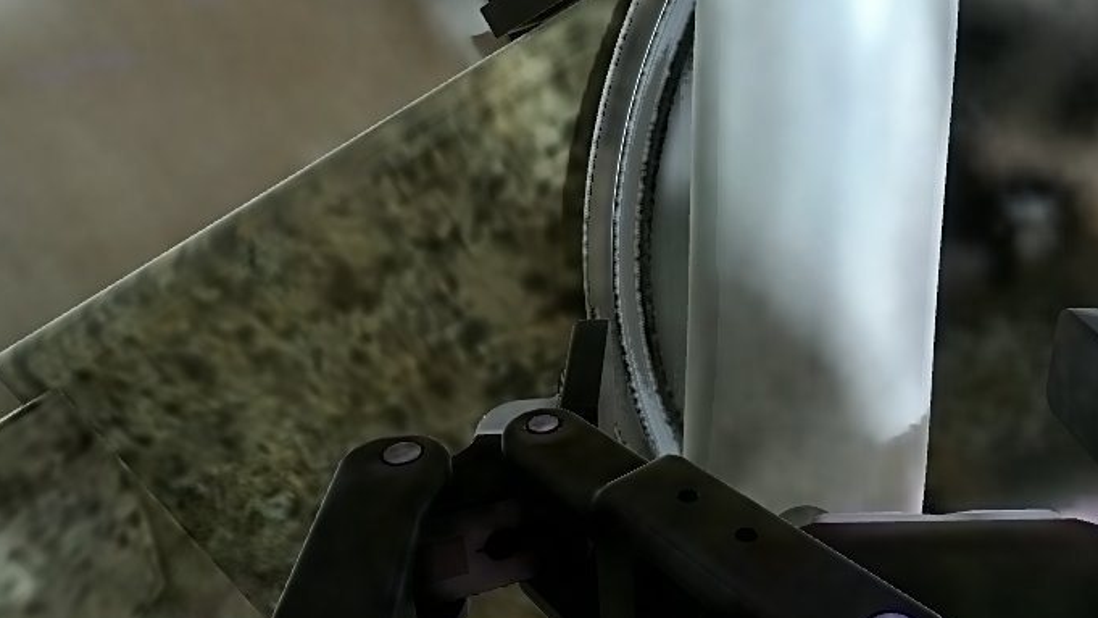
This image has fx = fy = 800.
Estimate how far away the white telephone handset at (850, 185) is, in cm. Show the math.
Actual size ~ 5.1 cm
Edges: (690, 177), (944, 190)
Size in the image = sqrt((944 - 690)**2 + (190 - 177)**2) = 254 px
Depth = focal length * actual size / size in the image = 800 * 5.1 / 254 = 16.1 cm
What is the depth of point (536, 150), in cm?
20.3
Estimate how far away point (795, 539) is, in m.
0.081
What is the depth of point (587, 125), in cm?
20.0
